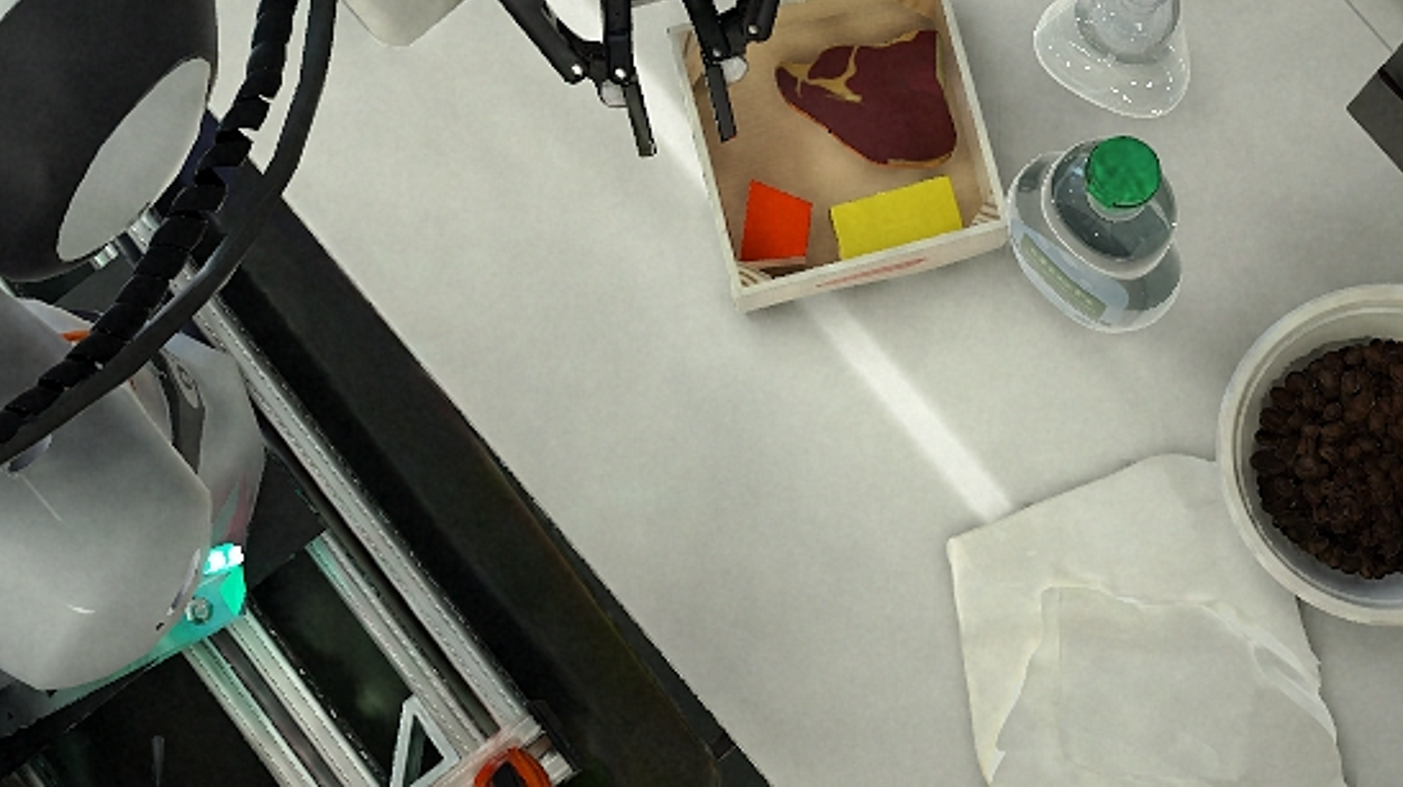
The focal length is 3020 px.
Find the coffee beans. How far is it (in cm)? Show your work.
Location: (1288, 490)
Edge pixels: (1259, 494), (1328, 465)
Apparent span = √((1328 − 1259)² + (494 − 465)²) = 75 px
True span ≈ 3.5 cm
Distance = focal length × true span ÷ apparent span = 3020 × 3.5 ÷ 75 = 140.9 cm
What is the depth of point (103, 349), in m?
0.88
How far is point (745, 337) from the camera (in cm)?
144.9
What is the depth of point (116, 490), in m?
1.08
